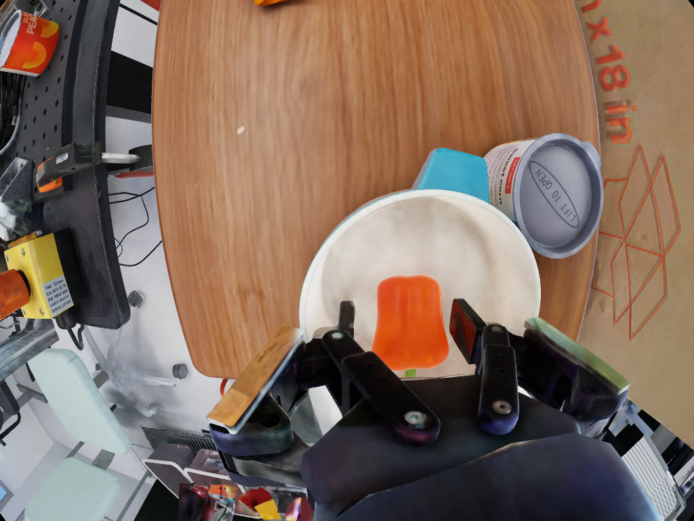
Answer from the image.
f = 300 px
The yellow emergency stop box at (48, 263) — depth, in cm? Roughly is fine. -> Its depth is about 17 centimeters.
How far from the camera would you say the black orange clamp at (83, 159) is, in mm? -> 150 millimeters or so.
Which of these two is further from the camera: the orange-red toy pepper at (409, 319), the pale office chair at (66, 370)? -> It would be the pale office chair.
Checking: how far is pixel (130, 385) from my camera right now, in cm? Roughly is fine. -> The depth is 118 centimeters.
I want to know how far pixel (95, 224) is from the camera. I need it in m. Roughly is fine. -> Looks like 0.20 meters.
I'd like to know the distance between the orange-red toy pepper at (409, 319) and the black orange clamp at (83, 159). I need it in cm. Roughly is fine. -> They're about 25 centimeters apart.
